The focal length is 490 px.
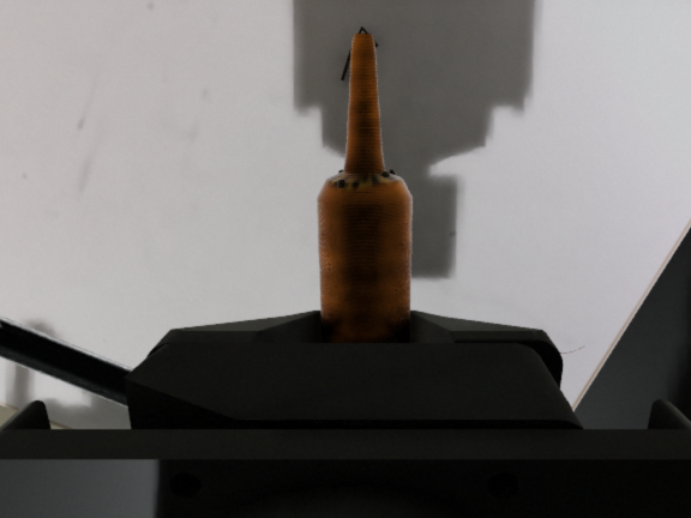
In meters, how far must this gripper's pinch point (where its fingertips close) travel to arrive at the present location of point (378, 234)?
0.043

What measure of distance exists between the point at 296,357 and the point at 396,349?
0.056 feet

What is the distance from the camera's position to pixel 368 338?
145 millimetres

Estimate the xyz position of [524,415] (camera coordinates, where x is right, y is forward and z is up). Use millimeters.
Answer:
(25, 65, -21)

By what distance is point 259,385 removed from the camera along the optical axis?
0.261 feet

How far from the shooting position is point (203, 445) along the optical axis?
64 millimetres

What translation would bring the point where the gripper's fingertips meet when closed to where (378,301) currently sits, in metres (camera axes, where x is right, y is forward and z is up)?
(0.002, -0.025, 0.011)

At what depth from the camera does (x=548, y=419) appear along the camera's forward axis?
0.209 feet

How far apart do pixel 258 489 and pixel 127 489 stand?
0.017 metres

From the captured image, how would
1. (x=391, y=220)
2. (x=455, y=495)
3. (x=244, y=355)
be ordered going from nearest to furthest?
(x=455, y=495)
(x=244, y=355)
(x=391, y=220)

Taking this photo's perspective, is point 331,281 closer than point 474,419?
No

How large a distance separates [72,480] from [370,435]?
0.124 ft

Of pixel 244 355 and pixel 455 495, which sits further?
pixel 244 355

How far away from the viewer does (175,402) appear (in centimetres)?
7.8

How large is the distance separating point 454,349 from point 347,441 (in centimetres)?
2.9

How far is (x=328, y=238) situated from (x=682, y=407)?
0.325 meters

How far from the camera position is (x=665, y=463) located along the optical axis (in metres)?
0.058

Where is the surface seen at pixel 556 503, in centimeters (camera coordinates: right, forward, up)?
(2.7, 6.0, -3.1)

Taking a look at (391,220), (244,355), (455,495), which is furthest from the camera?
(391,220)

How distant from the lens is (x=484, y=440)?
0.062 meters

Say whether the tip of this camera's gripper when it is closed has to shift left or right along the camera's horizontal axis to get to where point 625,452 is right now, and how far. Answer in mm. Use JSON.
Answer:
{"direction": "right", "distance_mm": 28}

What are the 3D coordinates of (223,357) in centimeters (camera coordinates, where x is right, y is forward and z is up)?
(-2.1, 8.5, -1.7)

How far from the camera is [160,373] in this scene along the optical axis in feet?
0.268

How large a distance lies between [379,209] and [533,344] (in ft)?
0.205

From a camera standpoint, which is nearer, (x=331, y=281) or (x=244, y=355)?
(x=244, y=355)

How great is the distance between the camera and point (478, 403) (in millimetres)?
69
